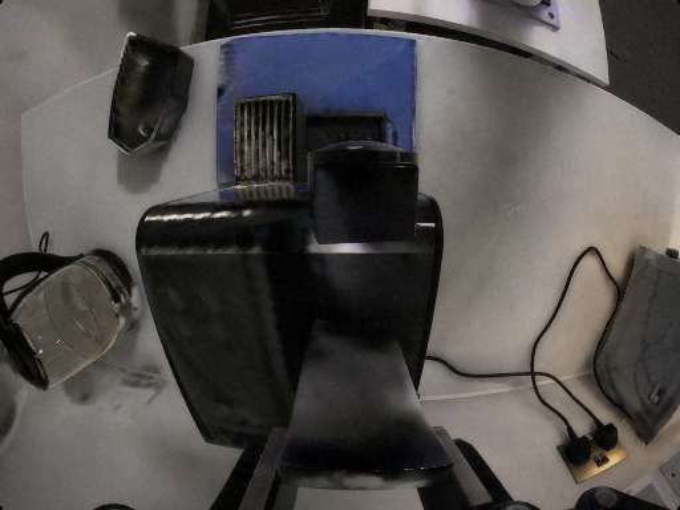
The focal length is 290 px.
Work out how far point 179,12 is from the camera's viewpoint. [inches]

~30.6 in

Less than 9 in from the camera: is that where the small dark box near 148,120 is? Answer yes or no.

no

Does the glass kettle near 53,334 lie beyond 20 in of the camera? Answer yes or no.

no

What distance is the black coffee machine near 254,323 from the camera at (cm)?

~14.8 cm

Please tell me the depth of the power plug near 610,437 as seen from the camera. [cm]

~26.5 cm

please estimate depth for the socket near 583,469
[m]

~0.249 m

